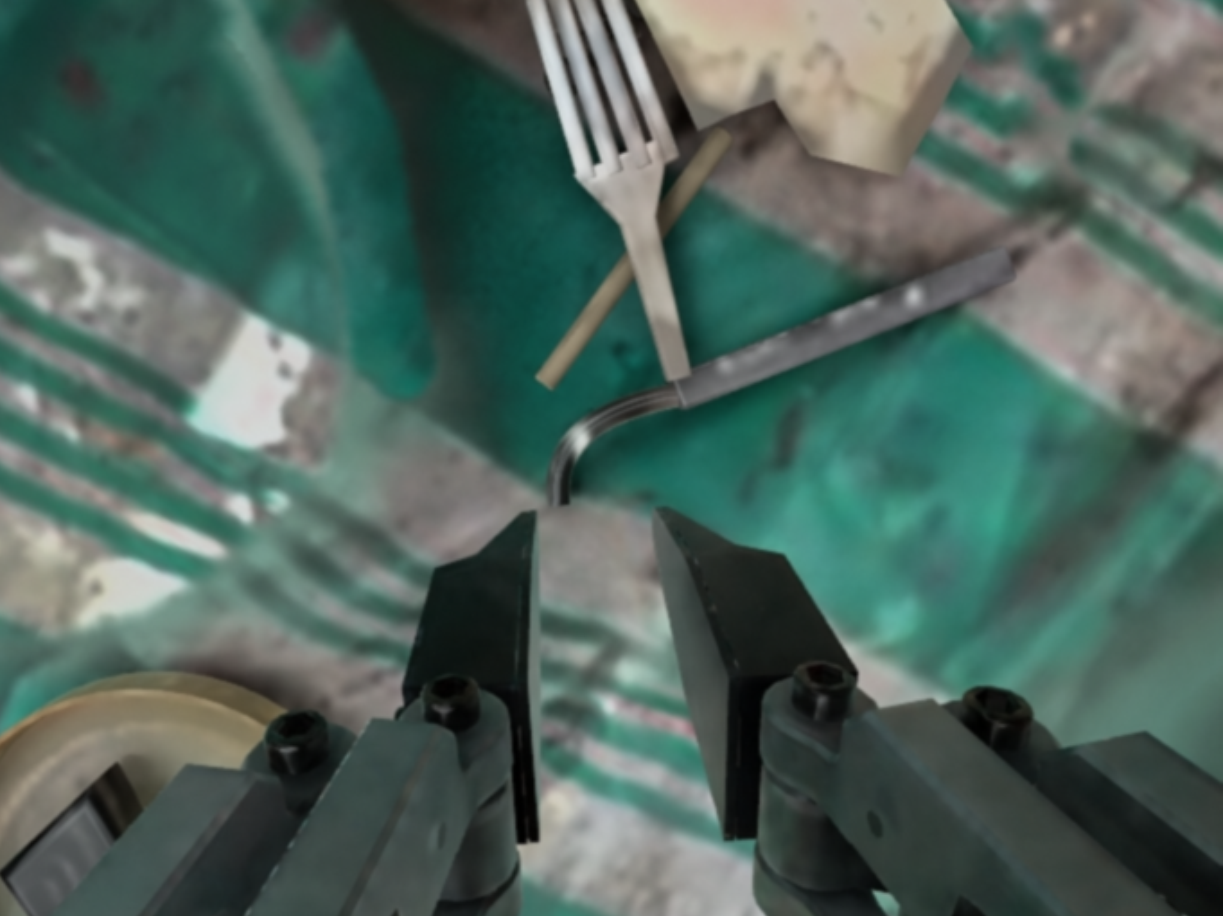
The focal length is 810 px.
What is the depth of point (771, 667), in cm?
8.0
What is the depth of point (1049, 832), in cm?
4.8
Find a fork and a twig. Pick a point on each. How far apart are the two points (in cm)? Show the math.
Fork: pixel (615, 176), depth ≈ 18.1 cm
Twig: pixel (598, 304), depth ≈ 19.2 cm
Difference across the image ≈ 2.6 cm
Depth difference = 19.2 - 18.1 = 1.1 cm
Total distance = √(difference across the image² + depth difference²) = √(2.6² + 1.1²) = 2.8 cm
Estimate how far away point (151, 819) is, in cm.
5.3
